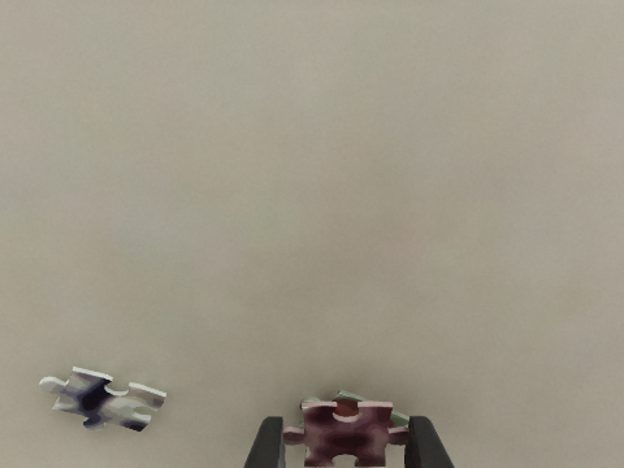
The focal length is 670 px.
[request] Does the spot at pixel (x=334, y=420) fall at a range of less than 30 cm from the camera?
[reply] Yep.
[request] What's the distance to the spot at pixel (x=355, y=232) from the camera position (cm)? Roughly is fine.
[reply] 11 cm.
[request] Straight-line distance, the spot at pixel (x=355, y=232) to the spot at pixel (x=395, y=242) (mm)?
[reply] 7 mm.
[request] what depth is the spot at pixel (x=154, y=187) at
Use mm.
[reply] 105 mm.
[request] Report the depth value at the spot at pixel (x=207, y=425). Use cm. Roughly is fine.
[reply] 15 cm.
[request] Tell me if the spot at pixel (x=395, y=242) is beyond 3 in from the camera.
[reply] Yep.
